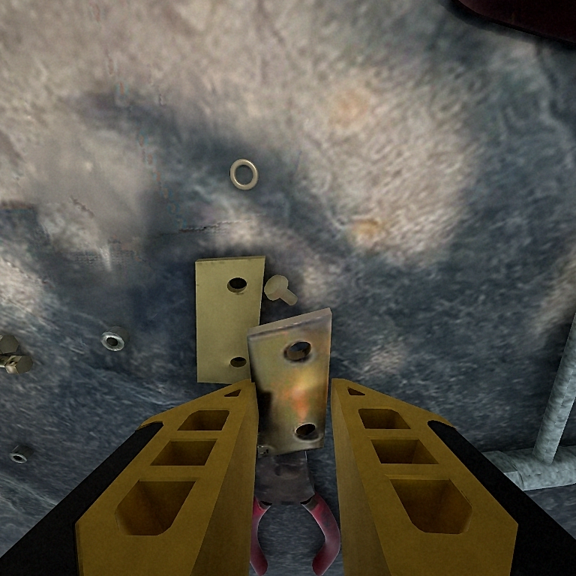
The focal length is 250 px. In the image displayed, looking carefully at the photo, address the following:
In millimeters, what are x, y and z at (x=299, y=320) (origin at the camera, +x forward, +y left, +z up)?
(75, -4, -10)

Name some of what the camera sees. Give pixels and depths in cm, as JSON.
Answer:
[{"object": "metal nut", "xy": [117, 341], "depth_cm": 11.6}, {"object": "screw", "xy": [279, 290], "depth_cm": 9.3}, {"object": "stained metal bracket plate", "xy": [294, 393], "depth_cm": 8.8}, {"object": "beige ring", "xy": [243, 187], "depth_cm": 8.6}]

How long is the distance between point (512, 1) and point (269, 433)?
151mm

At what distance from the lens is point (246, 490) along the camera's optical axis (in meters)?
0.07

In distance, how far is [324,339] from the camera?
3.06 inches

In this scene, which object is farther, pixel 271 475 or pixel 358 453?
pixel 271 475

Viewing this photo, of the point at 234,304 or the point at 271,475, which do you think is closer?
the point at 234,304

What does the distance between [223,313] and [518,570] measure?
97 millimetres

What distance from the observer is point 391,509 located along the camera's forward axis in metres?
0.04

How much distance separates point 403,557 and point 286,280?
2.97 inches

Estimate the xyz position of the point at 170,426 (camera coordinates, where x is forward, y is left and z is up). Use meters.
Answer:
(0.060, 0.029, -0.034)

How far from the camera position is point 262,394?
87mm

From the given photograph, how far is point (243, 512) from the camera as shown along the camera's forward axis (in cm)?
6.0

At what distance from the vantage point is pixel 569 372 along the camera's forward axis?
109 mm

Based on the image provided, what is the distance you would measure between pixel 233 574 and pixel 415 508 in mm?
39

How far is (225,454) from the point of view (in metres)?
0.05

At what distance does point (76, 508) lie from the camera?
0.129ft

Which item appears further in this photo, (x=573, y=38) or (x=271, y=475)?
(x=271, y=475)
